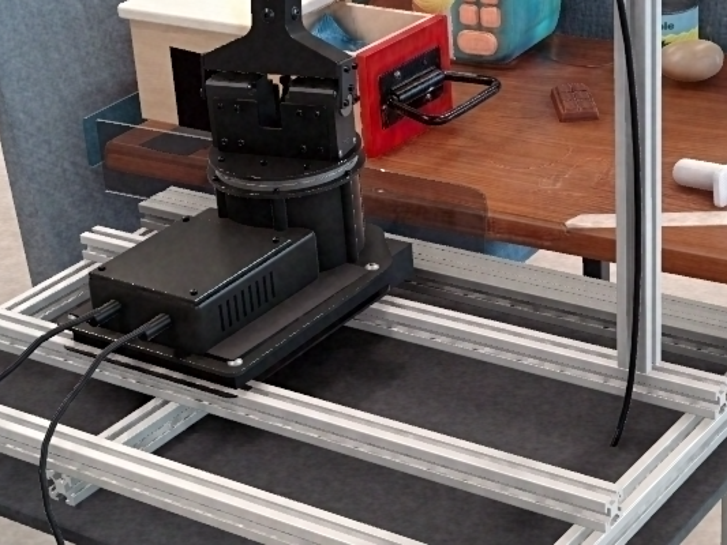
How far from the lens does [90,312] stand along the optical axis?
106.1 cm

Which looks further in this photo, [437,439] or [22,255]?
[22,255]

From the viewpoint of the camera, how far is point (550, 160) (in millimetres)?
1376

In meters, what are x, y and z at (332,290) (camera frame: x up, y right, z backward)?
(-0.012, -0.020, -1.118)

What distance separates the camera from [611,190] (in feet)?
4.311

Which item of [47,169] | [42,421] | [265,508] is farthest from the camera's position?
[47,169]

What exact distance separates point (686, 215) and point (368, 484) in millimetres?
370

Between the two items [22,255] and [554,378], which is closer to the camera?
[554,378]

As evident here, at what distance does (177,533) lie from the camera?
98.5 centimetres

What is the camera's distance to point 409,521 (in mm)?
980

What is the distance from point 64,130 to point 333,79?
0.437 meters

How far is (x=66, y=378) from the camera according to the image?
1.162 metres

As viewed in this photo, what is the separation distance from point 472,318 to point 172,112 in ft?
1.577

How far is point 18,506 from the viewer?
40.27 inches

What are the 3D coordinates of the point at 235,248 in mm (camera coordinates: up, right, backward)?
(15, -79, -1098)

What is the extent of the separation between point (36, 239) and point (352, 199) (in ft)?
1.422

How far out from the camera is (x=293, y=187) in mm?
1114
